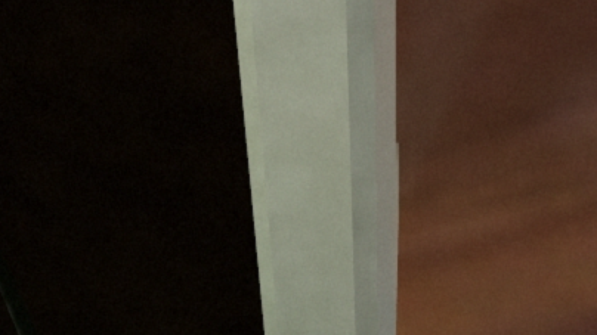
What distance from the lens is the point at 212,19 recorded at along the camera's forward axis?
10.5 cm

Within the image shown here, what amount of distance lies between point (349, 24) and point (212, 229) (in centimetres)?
7.0

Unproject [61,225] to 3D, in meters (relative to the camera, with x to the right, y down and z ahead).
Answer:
(-0.023, 0.006, 0.123)

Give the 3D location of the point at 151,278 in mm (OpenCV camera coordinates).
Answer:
(-15, 11, 125)

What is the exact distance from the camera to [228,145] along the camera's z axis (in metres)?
0.113

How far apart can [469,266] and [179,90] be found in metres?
0.140

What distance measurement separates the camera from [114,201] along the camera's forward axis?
120mm

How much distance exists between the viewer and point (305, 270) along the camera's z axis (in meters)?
0.061

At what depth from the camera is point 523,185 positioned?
0.741 feet

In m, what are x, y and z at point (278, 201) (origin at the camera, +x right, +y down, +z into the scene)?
(-0.001, 0.002, 0.058)

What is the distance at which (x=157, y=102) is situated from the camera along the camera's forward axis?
0.111 meters

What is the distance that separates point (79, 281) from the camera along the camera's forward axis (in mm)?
128

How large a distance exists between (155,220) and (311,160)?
0.217 feet

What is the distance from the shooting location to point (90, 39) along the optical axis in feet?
0.355

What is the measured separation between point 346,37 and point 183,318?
0.081 metres

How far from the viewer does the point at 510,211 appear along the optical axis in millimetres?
230

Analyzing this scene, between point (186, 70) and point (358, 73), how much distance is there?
0.057m
